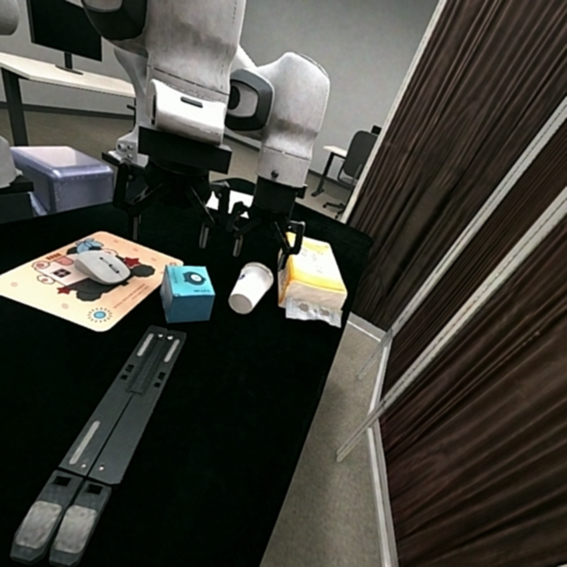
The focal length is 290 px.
What's the length of the vector from the black folded laptop stand at (147, 365) to the spot at pixel (306, 387)? Report lengths in centimeters. A rough figure will do.
25
Work out how far the yellow tissue pack at (314, 283) is from the camera's viewpoint. Report lengths in centimeters. A rough figure will do.
60
Find the real distance, not the image one, between the yellow tissue pack at (314, 283) and the small blue box at (179, 293). Report lengths in centimeters. A rough figure will do.
27
Would you say the white mouse at (103, 269) or the spot at pixel (111, 484) is farther from the camera?
white mouse at (103, 269)
Seen from the camera, which is farther off, the small blue box at (179, 293) or the white paper cup at (238, 300)?
white paper cup
which is deeper the cartoon mousepad at (147, 266) or the black folded laptop stand at (147, 365)
cartoon mousepad
what is distance of the spot at pixel (444, 201) to the camera
Report lengths in centimeters. A rough figure will do.
111
